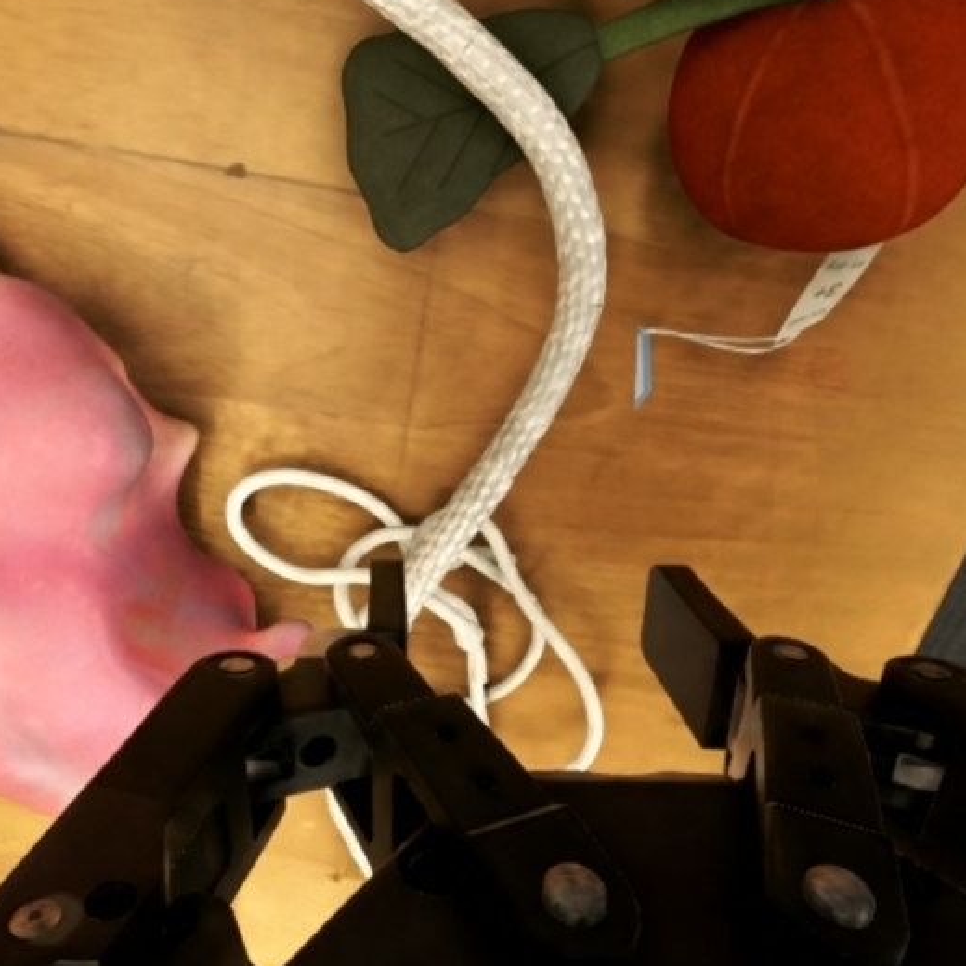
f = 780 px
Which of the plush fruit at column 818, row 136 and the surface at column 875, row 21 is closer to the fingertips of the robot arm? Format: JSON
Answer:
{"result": "plush fruit at column 818, row 136"}
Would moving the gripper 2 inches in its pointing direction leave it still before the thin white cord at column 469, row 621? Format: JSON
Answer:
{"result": true}
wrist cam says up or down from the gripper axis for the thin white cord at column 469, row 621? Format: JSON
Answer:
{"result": "down"}
